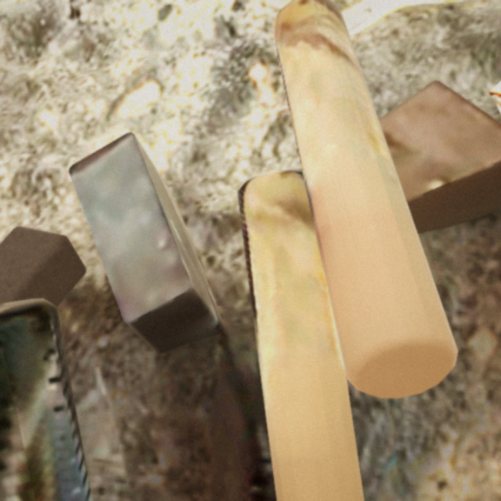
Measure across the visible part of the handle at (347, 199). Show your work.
Actual span: about 4.0 cm
Edge pixels: (311, 211), (400, 182)
Span in pixels = sqrt((400 - 311)^2 + (211 - 182)^2) = 94 px
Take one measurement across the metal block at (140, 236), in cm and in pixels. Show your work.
Actual span: about 10.4 cm
Edge pixels: (105, 145), (182, 345)
Span in pixels = sqrt((182 - 105)^2 + (345 - 145)^2) = 214 px
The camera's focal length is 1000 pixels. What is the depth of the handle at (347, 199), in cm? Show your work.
Distance from the camera = focal length * actual span / span in pixels = 1000 * 4.0 / 94 = 42.6 cm
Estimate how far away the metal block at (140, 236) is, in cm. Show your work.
Distance from the camera = focal length * actual span / span in pixels = 1000 * 10.4 / 214 = 48.6 cm
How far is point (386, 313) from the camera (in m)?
0.38
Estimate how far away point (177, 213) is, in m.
0.53
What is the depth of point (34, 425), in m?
0.42
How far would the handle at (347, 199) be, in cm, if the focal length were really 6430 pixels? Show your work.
Distance from the camera = focal length * actual span / span in pixels = 6430 * 4.0 / 94 = 273.6 cm
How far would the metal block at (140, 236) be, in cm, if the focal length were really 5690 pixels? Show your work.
Distance from the camera = focal length * actual span / span in pixels = 5690 * 10.4 / 214 = 276.5 cm
